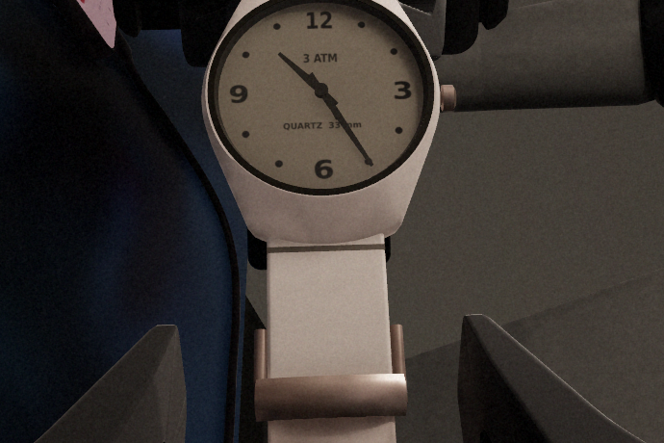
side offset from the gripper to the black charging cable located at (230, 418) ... 1.7 inches to the left.
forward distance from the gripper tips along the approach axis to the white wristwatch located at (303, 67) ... 1.1 inches.
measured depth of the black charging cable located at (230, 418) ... 16.9 inches.
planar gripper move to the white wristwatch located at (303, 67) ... 0.1 inches to the left; 1.2 inches up.
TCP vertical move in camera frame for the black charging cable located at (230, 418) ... Down.
